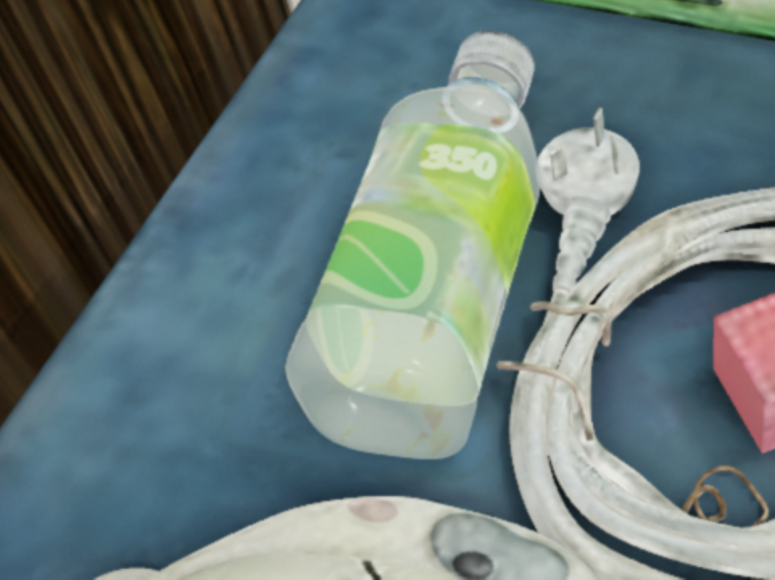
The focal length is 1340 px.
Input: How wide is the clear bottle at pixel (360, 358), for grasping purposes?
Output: Approx. 62 millimeters.
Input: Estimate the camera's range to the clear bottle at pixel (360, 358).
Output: Approx. 410 millimeters.
